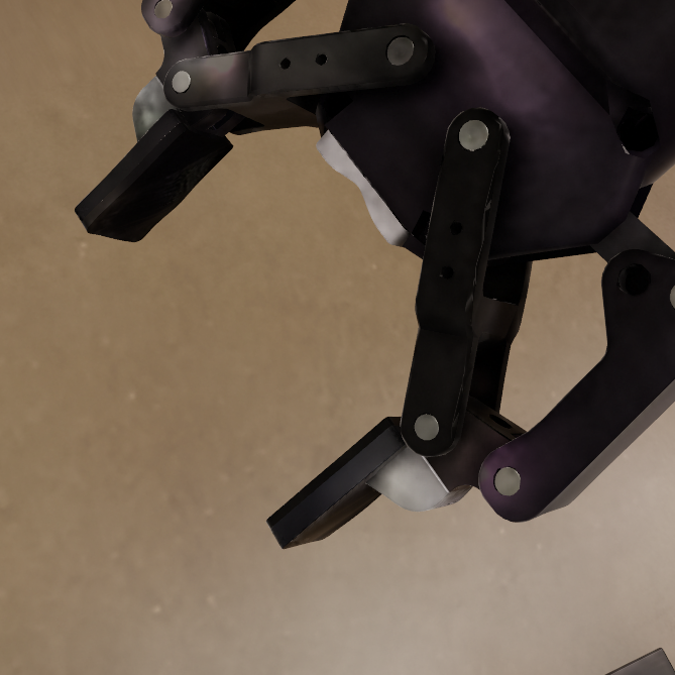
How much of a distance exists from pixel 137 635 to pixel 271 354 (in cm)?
30.3

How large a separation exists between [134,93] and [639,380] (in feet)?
3.60

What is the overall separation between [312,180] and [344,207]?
5.2cm

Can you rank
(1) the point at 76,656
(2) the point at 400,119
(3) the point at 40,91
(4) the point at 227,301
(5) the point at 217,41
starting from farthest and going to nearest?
(3) the point at 40,91, (4) the point at 227,301, (1) the point at 76,656, (5) the point at 217,41, (2) the point at 400,119

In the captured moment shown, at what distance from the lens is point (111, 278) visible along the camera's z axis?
1.06 meters

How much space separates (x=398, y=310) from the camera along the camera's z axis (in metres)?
1.10

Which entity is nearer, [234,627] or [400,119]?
[400,119]

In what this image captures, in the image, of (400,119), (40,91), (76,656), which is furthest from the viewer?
(40,91)

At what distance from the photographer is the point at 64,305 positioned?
1.04 metres

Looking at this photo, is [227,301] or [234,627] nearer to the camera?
[234,627]

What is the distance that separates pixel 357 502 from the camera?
219mm

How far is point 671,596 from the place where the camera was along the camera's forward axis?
0.99 meters

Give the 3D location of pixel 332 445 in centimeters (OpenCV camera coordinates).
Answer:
(-0.5, 10.7, 101.0)

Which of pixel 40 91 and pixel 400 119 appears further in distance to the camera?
pixel 40 91

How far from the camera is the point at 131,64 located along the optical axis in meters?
1.21

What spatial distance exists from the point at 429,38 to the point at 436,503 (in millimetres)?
94

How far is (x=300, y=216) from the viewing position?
1141 mm

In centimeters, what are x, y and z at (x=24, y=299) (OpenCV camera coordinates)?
(-32.0, -4.0, 103.6)

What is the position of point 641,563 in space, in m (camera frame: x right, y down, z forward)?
(0.301, 0.222, 1.001)

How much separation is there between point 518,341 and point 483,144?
0.93 metres

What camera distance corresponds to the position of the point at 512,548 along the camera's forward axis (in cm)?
98.7

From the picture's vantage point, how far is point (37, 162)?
1120 millimetres

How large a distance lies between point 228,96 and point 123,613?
0.76m
